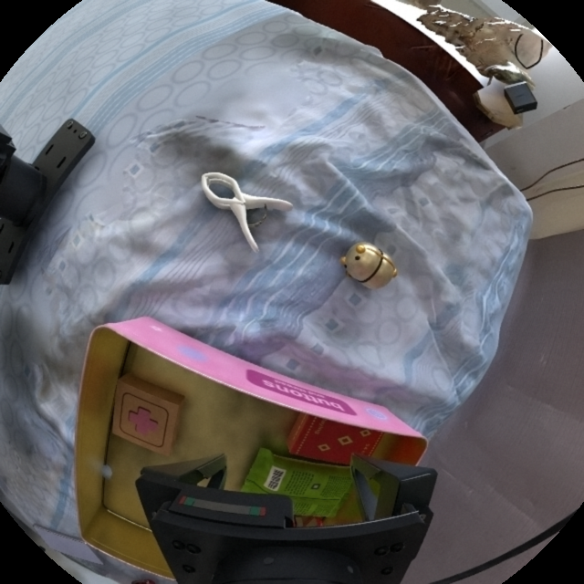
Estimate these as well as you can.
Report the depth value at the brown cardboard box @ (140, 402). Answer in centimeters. 16.6 cm
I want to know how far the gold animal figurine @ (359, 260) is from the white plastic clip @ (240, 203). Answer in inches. 4.2 in
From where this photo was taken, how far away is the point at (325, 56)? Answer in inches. 8.8 in
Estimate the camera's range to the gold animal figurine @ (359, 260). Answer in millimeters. 194 mm
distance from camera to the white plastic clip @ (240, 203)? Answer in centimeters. 19.1 cm
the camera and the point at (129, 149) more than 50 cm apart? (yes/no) No
